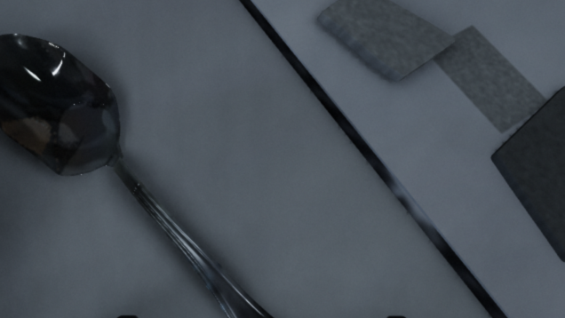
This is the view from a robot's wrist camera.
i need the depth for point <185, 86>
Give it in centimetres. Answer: 22.8
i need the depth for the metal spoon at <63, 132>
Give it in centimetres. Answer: 21.3
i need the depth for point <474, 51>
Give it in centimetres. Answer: 23.9
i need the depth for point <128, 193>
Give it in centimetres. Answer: 20.3
